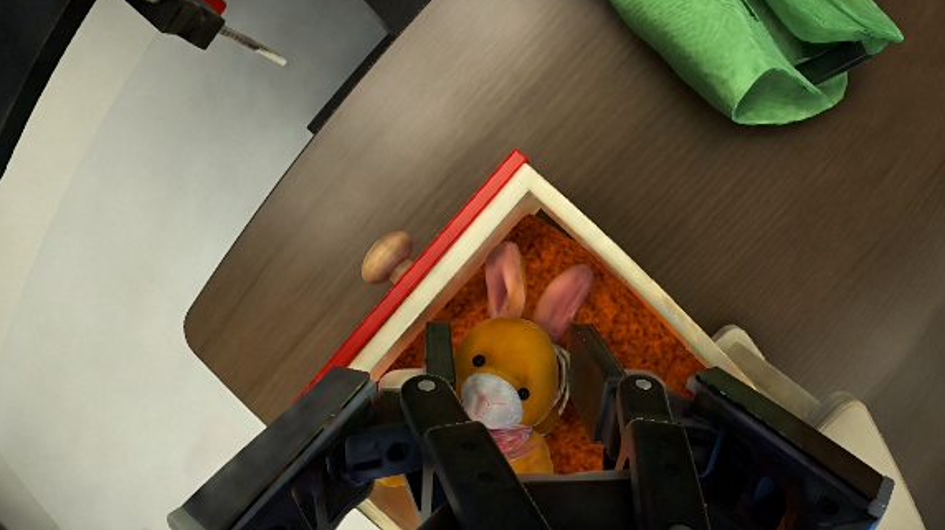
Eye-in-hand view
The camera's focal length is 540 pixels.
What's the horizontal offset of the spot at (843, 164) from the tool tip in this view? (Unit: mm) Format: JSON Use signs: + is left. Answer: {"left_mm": -168}
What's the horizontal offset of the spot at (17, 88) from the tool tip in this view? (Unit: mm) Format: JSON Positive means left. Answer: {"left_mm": 254}
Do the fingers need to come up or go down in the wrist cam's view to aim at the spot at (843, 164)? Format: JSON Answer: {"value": "up"}
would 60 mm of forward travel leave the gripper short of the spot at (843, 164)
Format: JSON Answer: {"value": false}
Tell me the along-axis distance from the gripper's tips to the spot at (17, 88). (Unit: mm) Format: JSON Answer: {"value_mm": 102}
